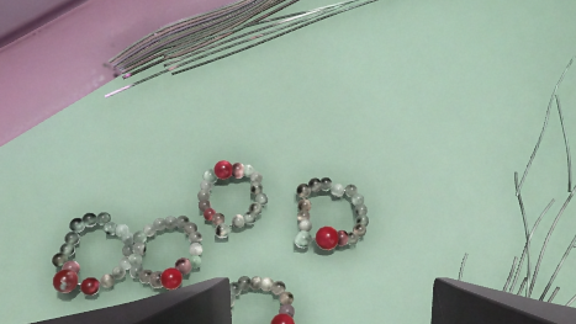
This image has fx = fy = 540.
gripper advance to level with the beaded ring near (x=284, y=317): 60mm
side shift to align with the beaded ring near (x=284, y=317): left by 13mm
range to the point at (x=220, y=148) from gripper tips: 114mm
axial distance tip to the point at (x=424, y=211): 90mm
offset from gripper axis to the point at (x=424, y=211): right by 36mm, down by 13mm
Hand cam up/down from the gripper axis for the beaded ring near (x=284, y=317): down
